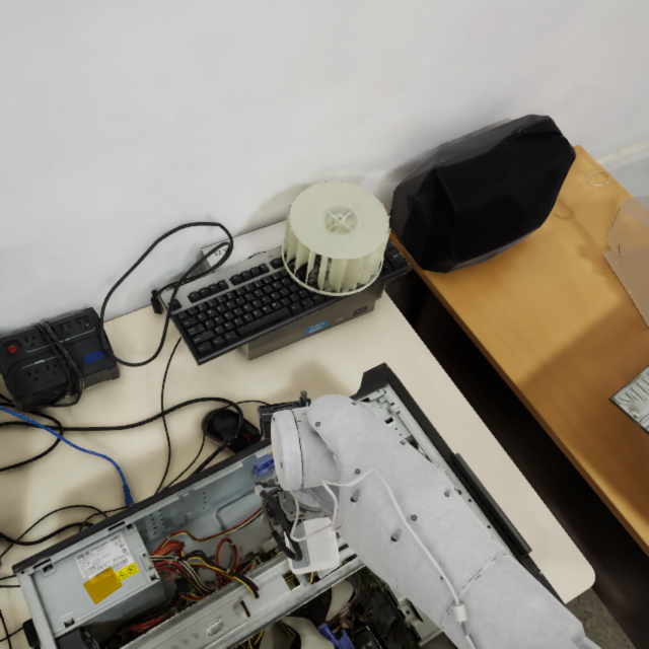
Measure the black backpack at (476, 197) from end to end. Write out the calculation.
Real span: about 39.3 cm
Opposite edges: (403, 246), (566, 137)
Span in the image = sqrt((566 - 403)^2 + (246 - 137)^2) = 196 px
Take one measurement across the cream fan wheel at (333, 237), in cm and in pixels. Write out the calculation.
Real span: about 18.7 cm
Opposite edges: (286, 226), (385, 249)
Span in the image = sqrt((385 - 286)^2 + (249 - 226)^2) = 102 px
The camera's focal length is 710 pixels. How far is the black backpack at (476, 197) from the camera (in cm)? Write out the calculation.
Depth = focal length * real span / span in the image = 710 * 39.3 / 196 = 142.4 cm
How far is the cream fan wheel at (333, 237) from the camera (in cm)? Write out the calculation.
Depth = focal length * real span / span in the image = 710 * 18.7 / 102 = 130.2 cm
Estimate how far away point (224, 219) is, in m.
1.34
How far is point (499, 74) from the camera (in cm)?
142.7
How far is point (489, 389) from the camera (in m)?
1.68
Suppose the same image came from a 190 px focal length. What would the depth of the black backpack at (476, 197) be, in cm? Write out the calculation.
Depth = focal length * real span / span in the image = 190 * 39.3 / 196 = 38.1 cm
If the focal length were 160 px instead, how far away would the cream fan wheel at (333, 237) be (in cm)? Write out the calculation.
Depth = focal length * real span / span in the image = 160 * 18.7 / 102 = 29.3 cm
